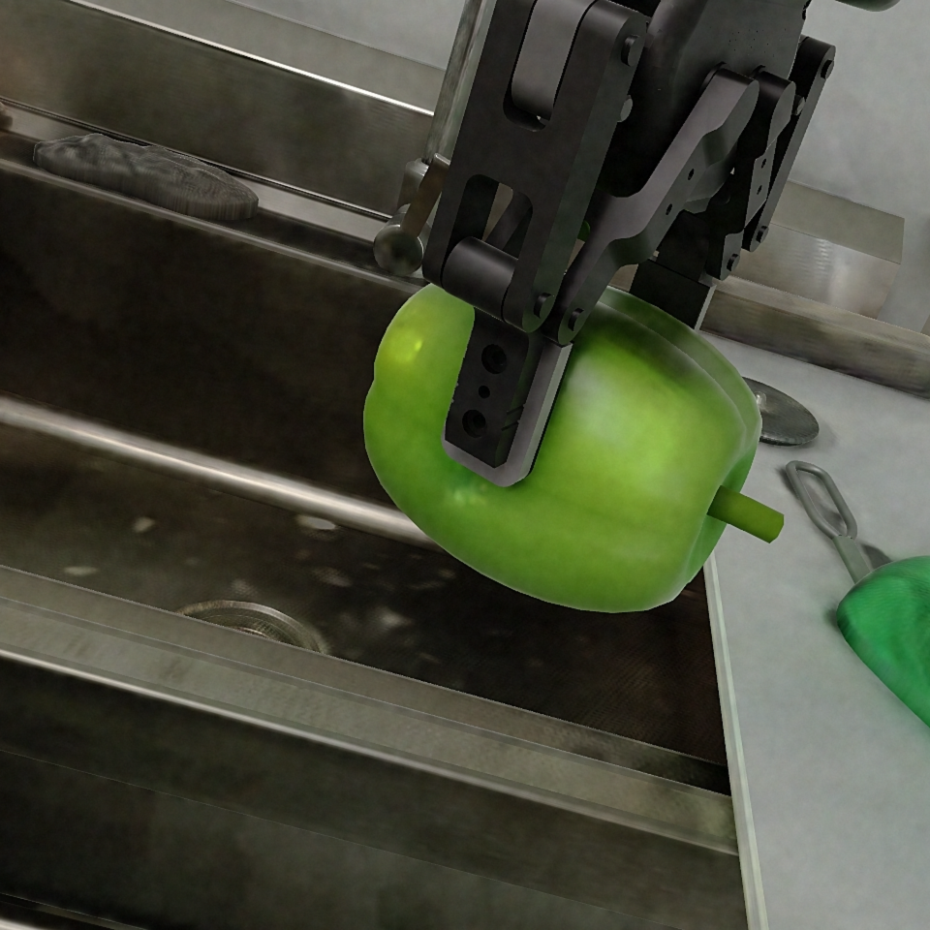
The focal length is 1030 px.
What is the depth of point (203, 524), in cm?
81.8
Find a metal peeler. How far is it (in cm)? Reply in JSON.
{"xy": [858, 572], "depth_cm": 53.6}
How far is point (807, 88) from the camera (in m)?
0.277
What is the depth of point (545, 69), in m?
0.178
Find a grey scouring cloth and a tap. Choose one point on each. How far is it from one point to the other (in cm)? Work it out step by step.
Grey scouring cloth: at (233, 198), depth ~ 79.9 cm
Tap: at (403, 248), depth ~ 73.6 cm
Difference in the image plane ~ 14.8 cm
Depth difference = 79.9 - 73.6 = 6.3 cm
Straight-line distance = sqrt(difference in the image plane**2 + depth difference**2) = sqrt(14.8**2 + 6.3**2) = 16.1 cm
